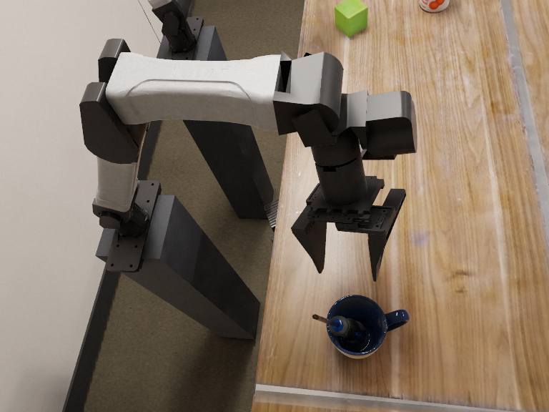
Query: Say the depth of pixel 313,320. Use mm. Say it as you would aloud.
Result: seven hundred eighteen millimetres
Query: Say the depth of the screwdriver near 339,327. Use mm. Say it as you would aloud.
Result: five hundred ninety-one millimetres
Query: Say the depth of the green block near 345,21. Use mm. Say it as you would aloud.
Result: nine hundred sixty-eight millimetres
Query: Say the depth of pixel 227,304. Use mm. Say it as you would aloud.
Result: one thousand two hundred fifty-three millimetres
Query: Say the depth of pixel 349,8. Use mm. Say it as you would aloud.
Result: nine hundred sixty-five millimetres
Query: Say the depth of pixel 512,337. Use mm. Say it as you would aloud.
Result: six hundred fifty-five millimetres
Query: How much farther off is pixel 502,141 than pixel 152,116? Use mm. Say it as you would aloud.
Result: three hundred thirty-six millimetres
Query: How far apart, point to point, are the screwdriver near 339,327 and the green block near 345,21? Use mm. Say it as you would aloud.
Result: seven hundred three millimetres
